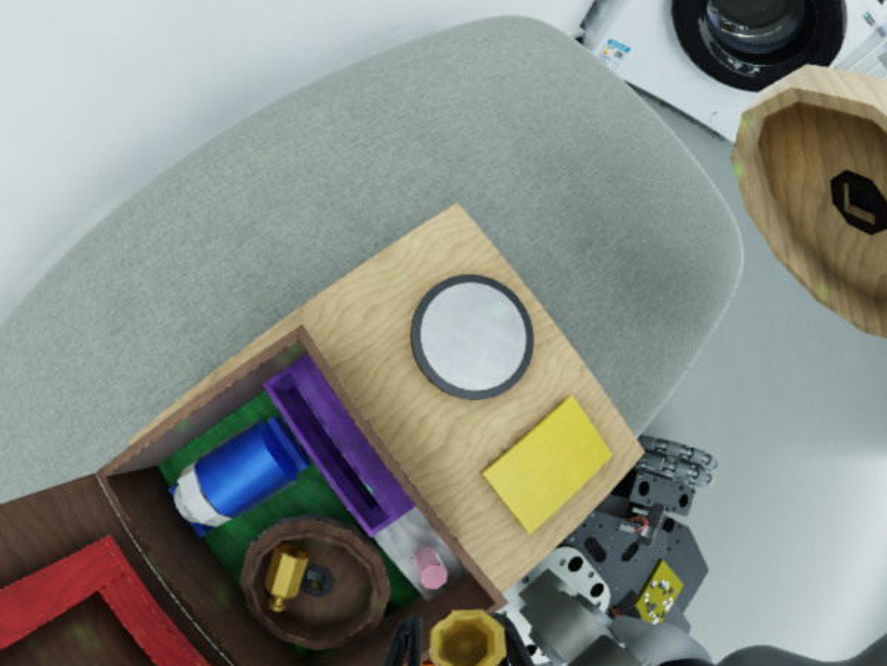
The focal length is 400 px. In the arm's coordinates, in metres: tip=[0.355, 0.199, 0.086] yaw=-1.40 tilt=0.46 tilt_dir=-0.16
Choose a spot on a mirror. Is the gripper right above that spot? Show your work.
Mirror: pixel (492, 325)
Spot straight below the gripper: (413, 519)
Error right in the image ≈ 0.049 m
Error up in the image ≈ 0.097 m
Image right, in the arm's axes = (cos(yaw), sin(yaw)) = (cos(-1.40), sin(-1.40)) = (0.170, -0.985)
Image up, in the arm's axes = (-sin(yaw), cos(yaw)) = (0.985, 0.170)
Move = error right · image right + error up · image up = 0.049 · (0.170, -0.985) + 0.097 · (0.985, 0.170) = (0.104, -0.032) m
Goal = tip + move = (0.355, 0.199) + (0.104, -0.032) = (0.459, 0.167) m
Length of the move = √(0.104² + (-0.032)²) = 0.109 m
Lined up (within 0.02 m)? 0.109 ≥ 0.02, so no
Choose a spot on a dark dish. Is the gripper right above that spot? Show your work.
Dark dish: pixel (343, 609)
Spot straight below the gripper: (413, 519)
Error right in the image ≈ -0.032 m
Error up in the image ≈ -0.047 m
Image right, in the arm's axes = (cos(yaw), sin(yaw)) = (cos(-1.40), sin(-1.40)) = (0.170, -0.985)
Image up, in the arm's axes = (-sin(yaw), cos(yaw)) = (0.985, 0.170)
Move = error right · image right + error up · image up = -0.032 · (0.170, -0.985) + (-0.047) · (0.985, 0.170) = (-0.052, 0.024) m
Goal = tip + move = (0.355, 0.199) + (-0.052, 0.024) = (0.303, 0.223) m
Length of the move = √((-0.052)² + 0.024²) = 0.057 m
Lined up (within 0.02 m)? 0.057 ≥ 0.02, so no
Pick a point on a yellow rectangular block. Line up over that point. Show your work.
Yellow rectangular block: pixel (552, 443)
Spot straight below the gripper: (413, 519)
Error right in the image ≈ 0.084 m
Error up in the image ≈ 0.029 m
Image right, in the arm's axes = (cos(yaw), sin(yaw)) = (cos(-1.40), sin(-1.40)) = (0.170, -0.985)
Image up, in the arm's axes = (-sin(yaw), cos(yaw)) = (0.985, 0.170)
Move = error right · image right + error up · image up = 0.084 · (0.170, -0.985) + 0.029 · (0.985, 0.170) = (0.043, -0.078) m
Goal = tip + move = (0.355, 0.199) + (0.043, -0.078) = (0.398, 0.121) m
Length of the move = √(0.043² + (-0.078)²) = 0.089 m
Lined up to begin with (within 0.02 m)? 0.089 ≥ 0.02, so no
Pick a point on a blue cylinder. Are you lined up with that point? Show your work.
Blue cylinder: pixel (244, 458)
Spot straight below the gripper: (413, 519)
Error right in the image ≈ -0.069 m
Error up in the image ≈ 0.028 m
Image right, in the arm's axes = (cos(yaw), sin(yaw)) = (cos(-1.40), sin(-1.40)) = (0.170, -0.985)
Image up, in the arm's axes = (-sin(yaw), cos(yaw)) = (0.985, 0.170)
Move = error right · image right + error up · image up = -0.069 · (0.170, -0.985) + 0.028 · (0.985, 0.170) = (0.016, 0.073) m
Goal = tip + move = (0.355, 0.199) + (0.016, 0.073) = (0.371, 0.272) m
Length of the move = √(0.016² + 0.073²) = 0.075 m
Lined up (within 0.02 m)? 0.075 ≥ 0.02, so no
